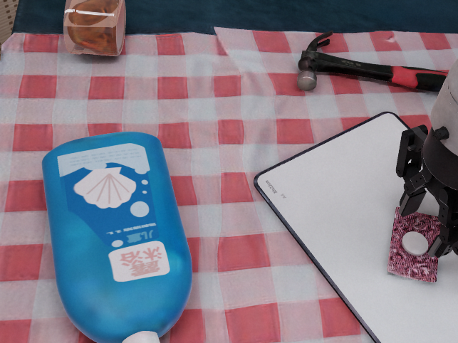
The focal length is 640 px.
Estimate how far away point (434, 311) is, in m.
0.667
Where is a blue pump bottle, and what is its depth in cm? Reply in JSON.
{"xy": [116, 287], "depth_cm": 58.1}
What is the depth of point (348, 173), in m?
0.771
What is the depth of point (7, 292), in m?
0.629
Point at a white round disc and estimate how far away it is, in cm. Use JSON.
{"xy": [417, 244], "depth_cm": 70.5}
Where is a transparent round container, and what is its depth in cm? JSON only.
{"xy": [87, 41], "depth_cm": 80.3}
